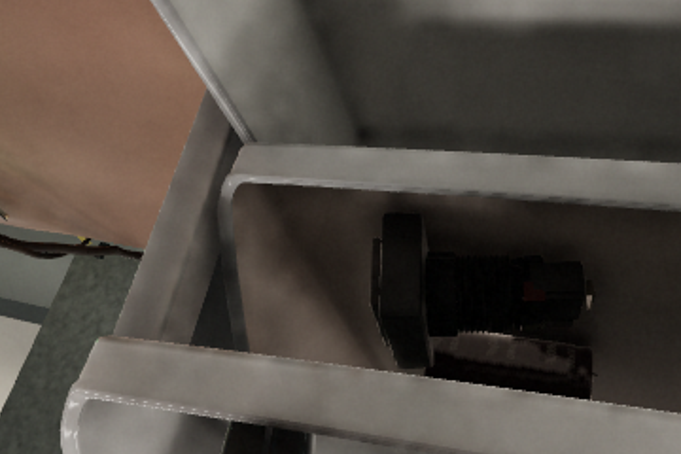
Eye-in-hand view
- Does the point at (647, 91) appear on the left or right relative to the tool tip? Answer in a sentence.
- The point at (647, 91) is positioned to the gripper's right.
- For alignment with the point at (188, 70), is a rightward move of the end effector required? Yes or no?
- No.
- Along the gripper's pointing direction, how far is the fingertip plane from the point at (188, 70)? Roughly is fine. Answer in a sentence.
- To be level with the point at (188, 70), the gripper must still advance 34 cm.
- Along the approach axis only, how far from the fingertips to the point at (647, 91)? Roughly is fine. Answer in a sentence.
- The fingertips would draw level with the point at (647, 91) after a forward move of 11 cm.
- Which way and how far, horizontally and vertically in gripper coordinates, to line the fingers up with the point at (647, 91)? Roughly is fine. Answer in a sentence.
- The sideways and vertical offset from the gripper's axis to the point at (647, 91) is 12 cm right and 7 cm up.
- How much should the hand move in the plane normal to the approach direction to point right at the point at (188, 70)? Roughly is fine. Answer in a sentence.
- The sideways and vertical offset from the gripper's axis to the point at (188, 70) is 9 cm left and 7 cm up.
